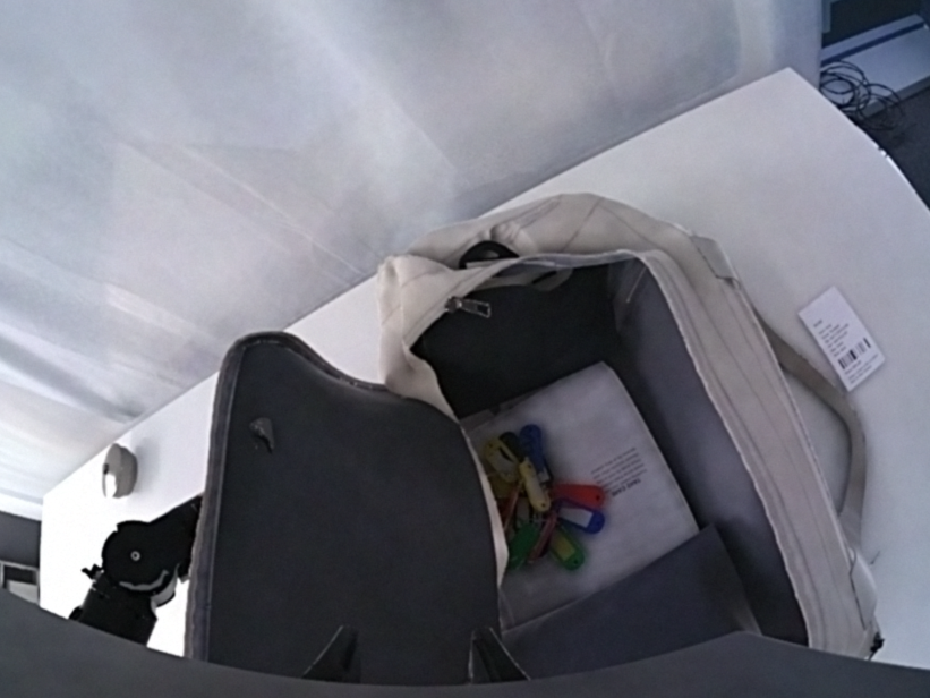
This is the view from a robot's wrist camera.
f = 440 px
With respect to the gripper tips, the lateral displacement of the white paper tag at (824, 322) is 0.375 m right.
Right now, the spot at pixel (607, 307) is 0.311 m from the gripper tips.
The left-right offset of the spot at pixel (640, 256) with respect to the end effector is 0.141 m right.
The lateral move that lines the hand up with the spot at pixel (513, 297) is 0.072 m right.
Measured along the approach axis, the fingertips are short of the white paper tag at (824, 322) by 0.171 m.
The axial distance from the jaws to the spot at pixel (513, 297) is 0.212 m.
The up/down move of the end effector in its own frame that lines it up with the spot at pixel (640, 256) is 0.148 m up.
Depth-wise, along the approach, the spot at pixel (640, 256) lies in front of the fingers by 0.138 m.
